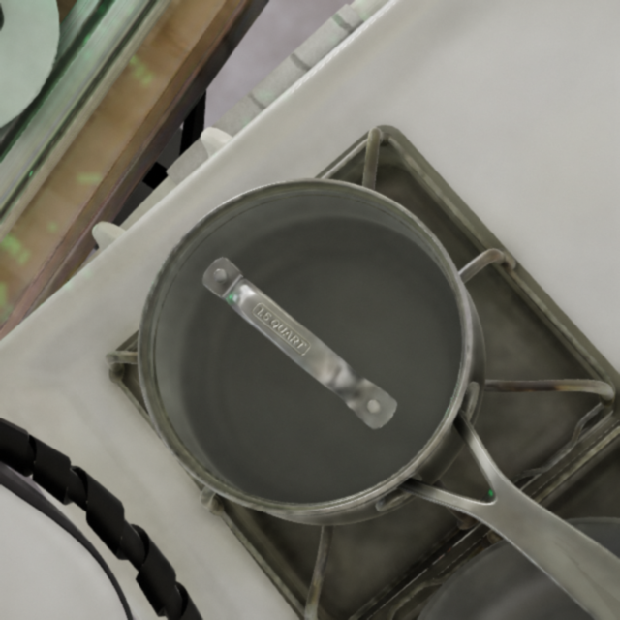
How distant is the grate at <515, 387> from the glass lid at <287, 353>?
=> Around 16.0 centimeters.
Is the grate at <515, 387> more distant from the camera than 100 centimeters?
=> No.
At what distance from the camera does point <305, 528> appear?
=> Around 91.2 centimeters.
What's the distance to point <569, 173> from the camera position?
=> Around 89.7 centimeters.
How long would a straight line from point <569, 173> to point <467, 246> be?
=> Around 7.3 centimeters.
